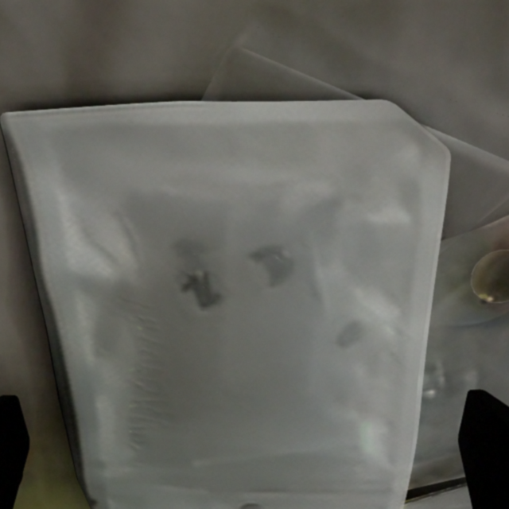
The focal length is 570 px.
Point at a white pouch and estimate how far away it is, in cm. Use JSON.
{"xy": [266, 301], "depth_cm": 10.9}
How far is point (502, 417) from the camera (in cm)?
9.6
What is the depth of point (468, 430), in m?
0.111
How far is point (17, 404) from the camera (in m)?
0.113
